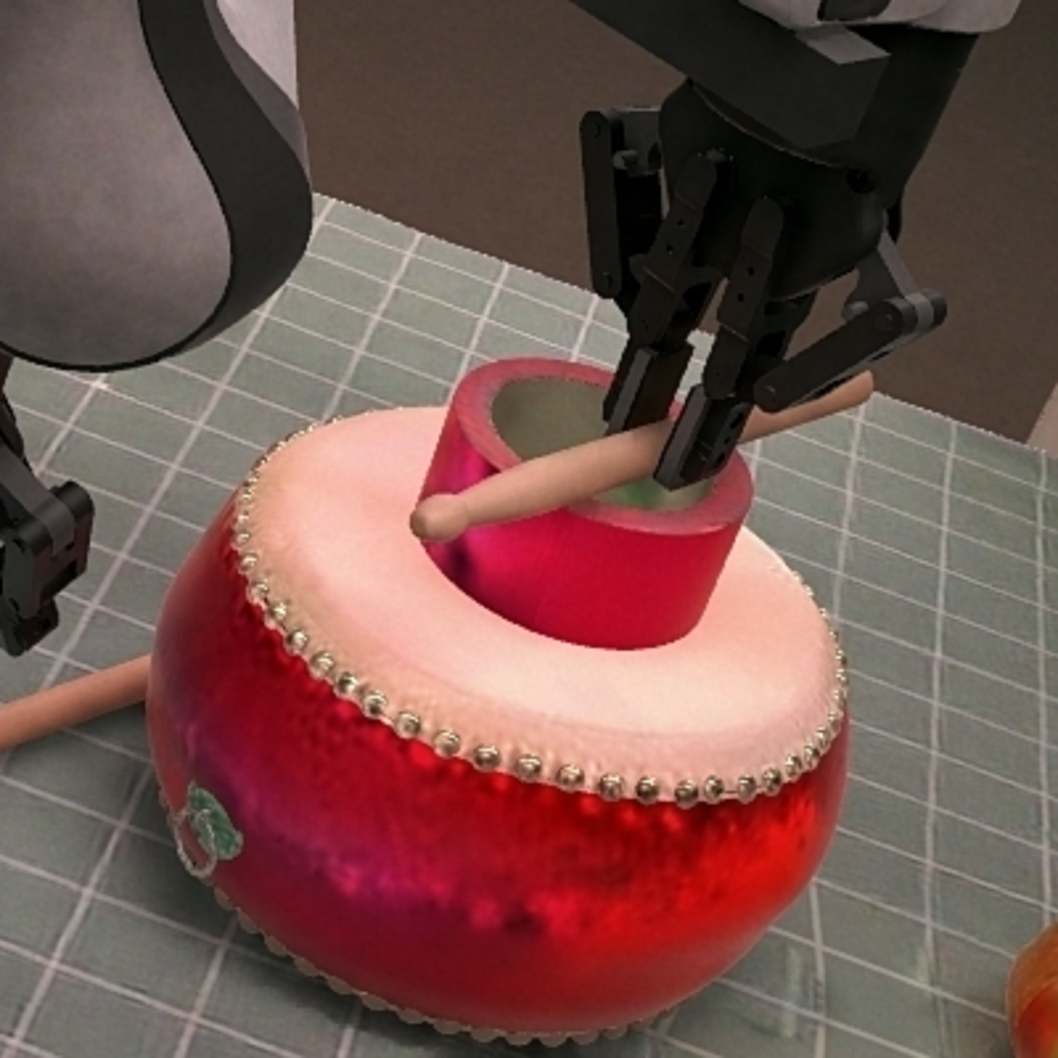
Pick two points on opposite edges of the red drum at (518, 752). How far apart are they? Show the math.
Actual size ≈ 23.1 cm
Endpoints: (161, 609), (816, 872)
Size in the image = √((816 - 161)² + (872 - 609)²) = 706 px
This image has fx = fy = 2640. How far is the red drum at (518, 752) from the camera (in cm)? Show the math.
Depth = focal length × actual size / size in the image = 2640 × 23.1 / 706 = 86.4 cm
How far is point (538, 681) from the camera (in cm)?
81.8
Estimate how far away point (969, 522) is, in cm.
127.5
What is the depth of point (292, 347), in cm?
122.8
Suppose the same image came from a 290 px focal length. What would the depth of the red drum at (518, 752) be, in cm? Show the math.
Depth = focal length × actual size / size in the image = 290 × 23.1 / 706 = 9.5 cm
